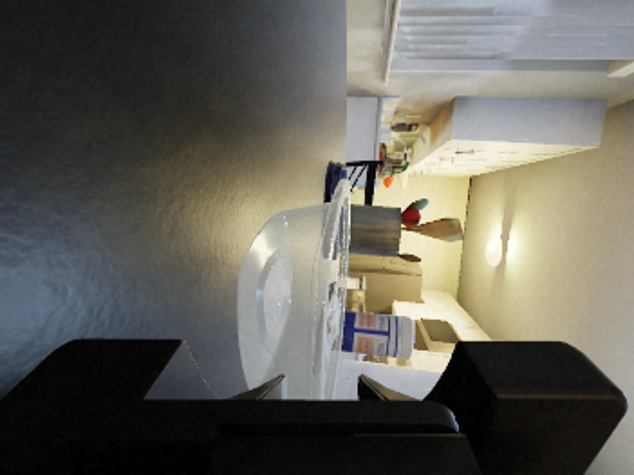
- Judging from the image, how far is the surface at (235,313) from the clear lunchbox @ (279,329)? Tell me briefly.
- Looks like 3.0 centimetres.
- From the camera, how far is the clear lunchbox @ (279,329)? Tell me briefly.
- The clear lunchbox @ (279,329) sits about 16.1 centimetres away.
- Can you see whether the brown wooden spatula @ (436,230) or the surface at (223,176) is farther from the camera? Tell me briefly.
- Probably the brown wooden spatula @ (436,230).
